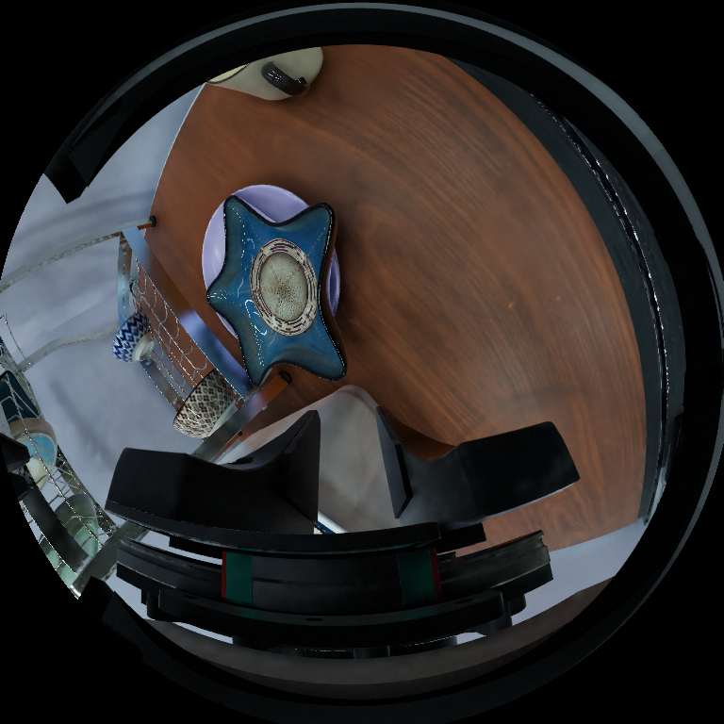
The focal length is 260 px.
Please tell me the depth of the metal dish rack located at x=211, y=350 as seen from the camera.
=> 28.3 cm
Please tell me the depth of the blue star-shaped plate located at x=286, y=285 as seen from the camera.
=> 24.8 cm
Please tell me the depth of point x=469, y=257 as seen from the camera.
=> 19.4 cm
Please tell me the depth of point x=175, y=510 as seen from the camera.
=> 2.8 cm
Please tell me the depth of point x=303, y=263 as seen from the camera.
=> 22.4 cm
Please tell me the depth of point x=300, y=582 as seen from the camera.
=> 2.3 cm
